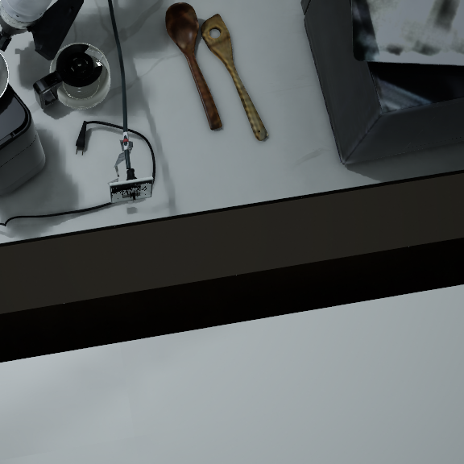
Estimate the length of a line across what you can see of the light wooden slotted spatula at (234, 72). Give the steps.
True size ≈ 29.7 cm
Edges: (207, 18), (266, 136)
Apparent size = √((266 − 207)² + (136 − 18)²) = 132 px
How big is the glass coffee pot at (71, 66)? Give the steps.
True size ≈ 13.6 cm
Edges: (45, 76), (110, 76)
Apparent size = 110 − 45 = 65 px
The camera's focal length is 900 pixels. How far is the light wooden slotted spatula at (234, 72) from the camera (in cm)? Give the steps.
Depth = focal length × true size / apparent size = 900 × 29.7 / 132 = 202.5 cm
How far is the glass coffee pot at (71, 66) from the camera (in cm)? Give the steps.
Depth = focal length × true size / apparent size = 900 × 13.6 / 65 = 188.3 cm
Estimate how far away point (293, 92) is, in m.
1.95
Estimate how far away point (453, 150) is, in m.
1.93
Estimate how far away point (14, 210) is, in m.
1.87
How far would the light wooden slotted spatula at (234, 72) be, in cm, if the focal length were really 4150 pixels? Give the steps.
Depth = focal length × true size / apparent size = 4150 × 29.7 / 132 = 933.8 cm
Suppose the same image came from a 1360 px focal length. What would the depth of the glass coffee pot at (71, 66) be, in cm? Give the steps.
Depth = focal length × true size / apparent size = 1360 × 13.6 / 65 = 284.6 cm
